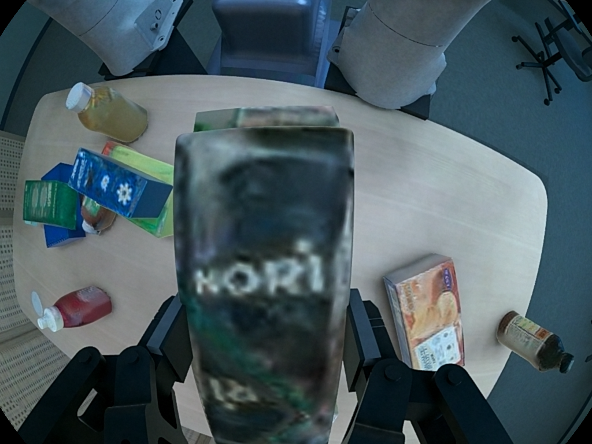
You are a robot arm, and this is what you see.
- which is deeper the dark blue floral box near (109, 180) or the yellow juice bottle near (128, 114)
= yellow juice bottle
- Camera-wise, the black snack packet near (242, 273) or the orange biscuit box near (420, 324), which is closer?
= black snack packet
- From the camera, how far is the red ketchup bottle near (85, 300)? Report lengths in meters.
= 0.288
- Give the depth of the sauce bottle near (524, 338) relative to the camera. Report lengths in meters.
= 0.246
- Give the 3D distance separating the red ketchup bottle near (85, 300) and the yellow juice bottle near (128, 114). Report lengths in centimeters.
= 31.9
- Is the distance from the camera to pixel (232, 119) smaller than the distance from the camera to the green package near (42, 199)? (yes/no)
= yes
